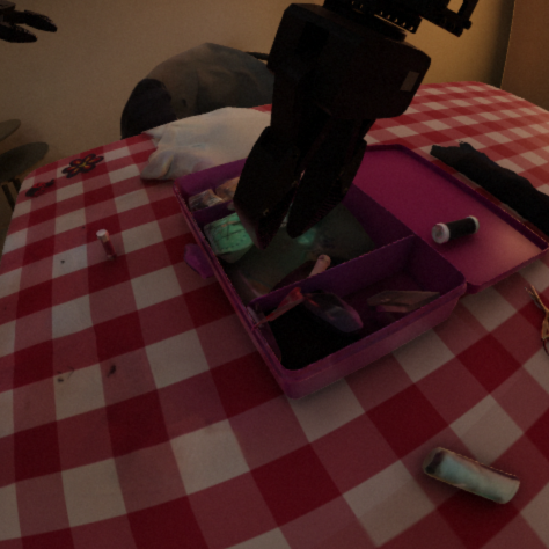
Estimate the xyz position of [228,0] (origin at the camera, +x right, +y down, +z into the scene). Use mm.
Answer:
(-257, -1431, 1577)

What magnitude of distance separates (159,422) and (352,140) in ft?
0.79

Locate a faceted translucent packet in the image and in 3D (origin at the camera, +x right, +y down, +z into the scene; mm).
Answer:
(336,317), at (44, 31, 262)

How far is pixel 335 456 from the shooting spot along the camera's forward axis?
9.05 inches

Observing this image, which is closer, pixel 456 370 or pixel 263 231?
pixel 263 231

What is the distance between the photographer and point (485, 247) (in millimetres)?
349

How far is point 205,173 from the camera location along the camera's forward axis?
420 millimetres

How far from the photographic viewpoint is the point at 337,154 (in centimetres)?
24.3

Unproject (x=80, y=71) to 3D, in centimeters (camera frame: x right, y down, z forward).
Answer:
(-99.0, -99.9, 150.0)

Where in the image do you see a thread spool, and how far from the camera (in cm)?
(439, 460), 20.0 cm

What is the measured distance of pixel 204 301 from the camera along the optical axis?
336 millimetres

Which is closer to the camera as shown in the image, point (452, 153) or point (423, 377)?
point (423, 377)

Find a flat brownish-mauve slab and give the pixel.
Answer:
(380, 304)

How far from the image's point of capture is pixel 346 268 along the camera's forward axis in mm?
300

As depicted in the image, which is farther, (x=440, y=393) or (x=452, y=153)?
(x=452, y=153)

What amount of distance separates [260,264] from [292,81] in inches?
7.60

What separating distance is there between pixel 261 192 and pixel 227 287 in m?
0.10

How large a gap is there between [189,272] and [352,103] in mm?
244

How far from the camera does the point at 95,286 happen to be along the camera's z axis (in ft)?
1.17

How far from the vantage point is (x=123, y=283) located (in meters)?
0.36

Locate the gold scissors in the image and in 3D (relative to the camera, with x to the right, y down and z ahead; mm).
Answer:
(543,335), at (245, 60, 277)
